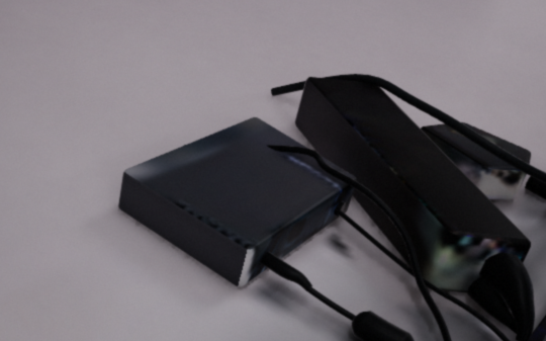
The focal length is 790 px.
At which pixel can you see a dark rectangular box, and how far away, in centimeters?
(250,209), 46.2 centimeters

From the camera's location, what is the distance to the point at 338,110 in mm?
570

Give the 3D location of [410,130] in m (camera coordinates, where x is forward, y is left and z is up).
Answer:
(0.567, -0.097, 0.029)

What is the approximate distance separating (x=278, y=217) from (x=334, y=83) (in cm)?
17.9

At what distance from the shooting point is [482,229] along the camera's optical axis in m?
0.472

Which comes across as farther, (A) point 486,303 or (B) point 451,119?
(B) point 451,119

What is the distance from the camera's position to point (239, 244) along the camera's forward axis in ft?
1.418

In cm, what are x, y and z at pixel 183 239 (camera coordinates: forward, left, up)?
(45.5, 5.1, -4.0)

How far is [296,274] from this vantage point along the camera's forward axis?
0.439m

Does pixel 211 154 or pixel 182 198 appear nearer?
pixel 182 198

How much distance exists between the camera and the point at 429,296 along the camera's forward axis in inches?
17.98

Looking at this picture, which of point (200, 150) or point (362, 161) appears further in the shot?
point (362, 161)

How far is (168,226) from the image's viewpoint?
0.459m

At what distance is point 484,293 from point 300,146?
0.512 ft

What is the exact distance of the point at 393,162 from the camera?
520 mm

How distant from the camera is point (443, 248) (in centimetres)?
46.8

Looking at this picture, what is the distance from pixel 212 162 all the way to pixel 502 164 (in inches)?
8.87
